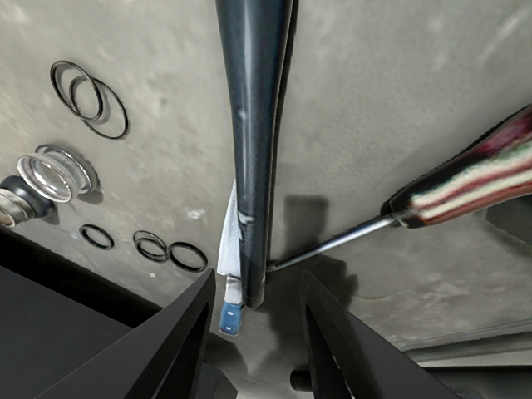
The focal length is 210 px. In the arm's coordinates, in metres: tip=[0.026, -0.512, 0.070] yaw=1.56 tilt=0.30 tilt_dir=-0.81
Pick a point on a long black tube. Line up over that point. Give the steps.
Long black tube: pixel (254, 61)
Spot straight below the gripper: (278, 205)
Gap right in the image ≈ -0.011 m
Gap up in the image ≈ 0.089 m
Image right, in the arm's axes = (cos(yaw), sin(yaw)) = (cos(1.56), sin(1.56)) = (0.011, 1.000)
Image up, in the arm's axes = (-sin(yaw), cos(yaw)) = (-1.000, 0.011)
Move = gap right × image right + gap up × image up = -0.011 × (0.011, 1.000) + 0.089 × (-1.000, 0.011) = (-0.089, -0.010) m
New position = tip + move = (0.026, -0.512) + (-0.089, -0.010) = (-0.063, -0.522) m
Length of the move = √((-0.089)² + (-0.010)²) = 0.090 m
Lined up before moving (within 0.02 m)? 0.090 ≥ 0.02, so no
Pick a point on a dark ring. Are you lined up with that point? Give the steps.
Dark ring: pixel (82, 229)
Spot straight below the gripper: (278, 205)
Gap right in the image ≈ -0.205 m
Gap up in the image ≈ -0.071 m
Image right, in the arm's axes = (cos(yaw), sin(yaw)) = (cos(1.56), sin(1.56)) = (0.011, 1.000)
Image up, in the arm's axes = (-sin(yaw), cos(yaw)) = (-1.000, 0.011)
Move = gap right × image right + gap up × image up = -0.205 × (0.011, 1.000) + (-0.071) × (-1.000, 0.011) = (0.069, -0.206) m
New position = tip + move = (0.026, -0.512) + (0.069, -0.206) = (0.095, -0.718) m
Length of the move = √(0.069² + (-0.206)²) = 0.217 m
Lined up (within 0.02 m)? 0.217 ≥ 0.02, so no
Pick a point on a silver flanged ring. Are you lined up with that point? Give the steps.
Silver flanged ring: pixel (28, 165)
Spot straight below the gripper: (278, 205)
Gap right in the image ≈ -0.194 m
Gap up in the image ≈ 0.013 m
Image right, in the arm's axes = (cos(yaw), sin(yaw)) = (cos(1.56), sin(1.56)) = (0.011, 1.000)
Image up, in the arm's axes = (-sin(yaw), cos(yaw)) = (-1.000, 0.011)
Move = gap right × image right + gap up × image up = -0.194 × (0.011, 1.000) + 0.013 × (-1.000, 0.011) = (-0.015, -0.194) m
New position = tip + move = (0.026, -0.512) + (-0.015, -0.194) = (0.011, -0.706) m
Length of the move = √((-0.015)² + (-0.194)²) = 0.195 m
Lined up (within 0.02 m)? 0.195 ≥ 0.02, so no
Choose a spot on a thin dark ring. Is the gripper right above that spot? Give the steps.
Thin dark ring: pixel (185, 245)
Spot straight below the gripper: (278, 205)
Gap right in the image ≈ -0.085 m
Gap up in the image ≈ -0.063 m
Image right, in the arm's axes = (cos(yaw), sin(yaw)) = (cos(1.56), sin(1.56)) = (0.011, 1.000)
Image up, in the arm's axes = (-sin(yaw), cos(yaw)) = (-1.000, 0.011)
Move = gap right × image right + gap up × image up = -0.085 × (0.011, 1.000) + (-0.063) × (-1.000, 0.011) = (0.062, -0.086) m
New position = tip + move = (0.026, -0.512) + (0.062, -0.086) = (0.088, -0.598) m
Length of the move = √(0.062² + (-0.086)²) = 0.106 m
Lined up (within 0.02 m)? 0.106 ≥ 0.02, so no
